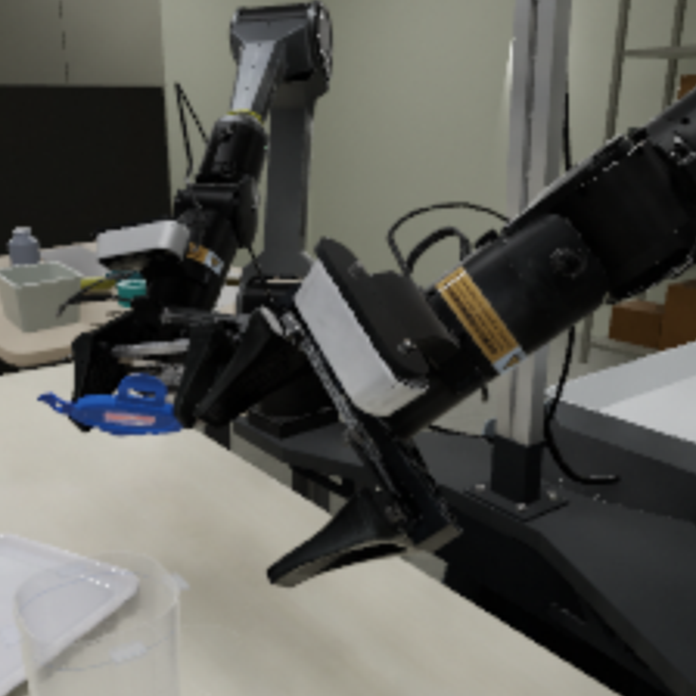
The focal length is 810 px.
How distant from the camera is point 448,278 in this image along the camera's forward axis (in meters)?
0.391

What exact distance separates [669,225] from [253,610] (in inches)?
17.39

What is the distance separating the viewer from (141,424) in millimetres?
600

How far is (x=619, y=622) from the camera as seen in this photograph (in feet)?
1.926

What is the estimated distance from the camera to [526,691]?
1.834ft

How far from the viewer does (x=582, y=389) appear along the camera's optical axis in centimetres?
102.4

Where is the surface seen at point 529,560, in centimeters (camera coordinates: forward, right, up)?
(71.4, 15.7, -19.0)

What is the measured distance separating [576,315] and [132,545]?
51.3cm

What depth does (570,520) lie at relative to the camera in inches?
28.30

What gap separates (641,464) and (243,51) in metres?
0.591

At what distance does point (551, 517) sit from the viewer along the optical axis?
72.5 cm

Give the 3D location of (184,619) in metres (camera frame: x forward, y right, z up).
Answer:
(0.626, -0.133, -0.221)

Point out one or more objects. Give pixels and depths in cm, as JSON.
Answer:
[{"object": "clear container", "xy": [66, 622], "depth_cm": 39.8}, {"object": "blue lid", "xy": [125, 421], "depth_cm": 59.3}]

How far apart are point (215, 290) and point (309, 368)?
0.753 ft

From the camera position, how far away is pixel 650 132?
37.7cm
